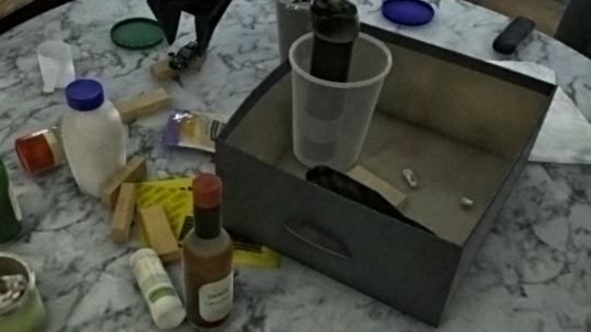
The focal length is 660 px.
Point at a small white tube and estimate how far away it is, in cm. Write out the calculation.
Pixel: (167, 314)
Opposite edges: (145, 298), (172, 285)
Span in pixels = sqrt((172 - 145)**2 + (298 - 285)**2) = 30 px
Physical span ~ 3.0 cm
Depth = focal length * physical span / span in pixels = 660 * 3.0 / 30 = 66.0 cm
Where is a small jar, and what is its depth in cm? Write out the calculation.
Pixel: (51, 143)
Opposite edges: (41, 130), (54, 165)
Span in pixels = sqrt((54 - 41)**2 + (165 - 130)**2) = 37 px
Physical span ~ 4.5 cm
Depth = focal length * physical span / span in pixels = 660 * 4.5 / 37 = 80.3 cm
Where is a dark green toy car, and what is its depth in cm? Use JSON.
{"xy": [183, 60], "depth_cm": 94.0}
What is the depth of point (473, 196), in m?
0.793
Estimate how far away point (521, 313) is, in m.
0.680
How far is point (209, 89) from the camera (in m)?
0.938
